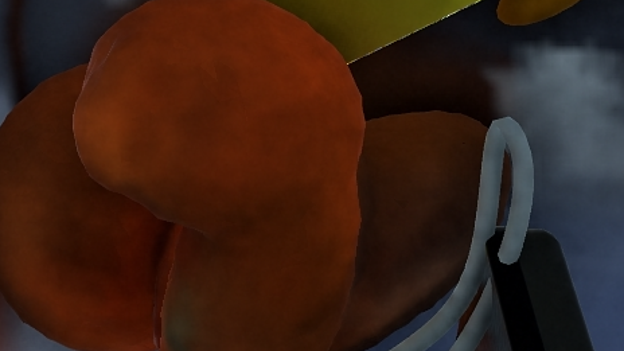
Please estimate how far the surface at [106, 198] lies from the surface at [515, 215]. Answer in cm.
4.7 centimeters
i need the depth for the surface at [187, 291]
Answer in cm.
10.4 centimeters
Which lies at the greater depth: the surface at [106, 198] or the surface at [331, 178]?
the surface at [106, 198]
